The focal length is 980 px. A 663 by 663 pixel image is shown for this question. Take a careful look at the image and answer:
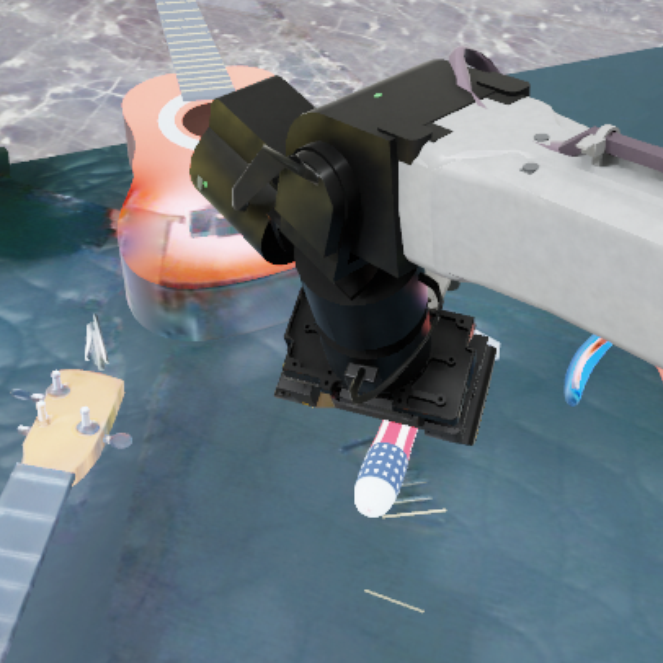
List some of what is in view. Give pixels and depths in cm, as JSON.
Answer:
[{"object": "flag handled screwdriver", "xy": [381, 472], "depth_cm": 63.0}]

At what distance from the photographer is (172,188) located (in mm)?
782

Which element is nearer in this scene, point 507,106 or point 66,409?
point 507,106

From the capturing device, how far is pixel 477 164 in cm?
32.4

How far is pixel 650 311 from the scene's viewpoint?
0.293m

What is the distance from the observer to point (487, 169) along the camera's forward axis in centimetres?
32.1

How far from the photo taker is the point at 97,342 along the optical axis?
73.5 centimetres

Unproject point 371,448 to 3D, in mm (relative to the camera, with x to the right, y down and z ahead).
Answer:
(27, 77, 654)

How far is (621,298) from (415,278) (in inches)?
5.36

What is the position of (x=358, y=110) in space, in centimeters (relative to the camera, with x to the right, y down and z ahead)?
(1.0, -8.2, 35.9)

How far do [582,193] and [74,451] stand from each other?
39.9cm

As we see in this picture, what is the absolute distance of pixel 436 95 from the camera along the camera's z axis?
36.4cm

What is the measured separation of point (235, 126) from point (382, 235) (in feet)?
0.381

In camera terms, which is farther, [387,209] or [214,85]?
[214,85]

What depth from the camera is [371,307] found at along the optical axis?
420mm

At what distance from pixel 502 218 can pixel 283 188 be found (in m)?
0.095

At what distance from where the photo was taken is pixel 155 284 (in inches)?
27.89

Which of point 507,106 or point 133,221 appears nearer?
point 507,106
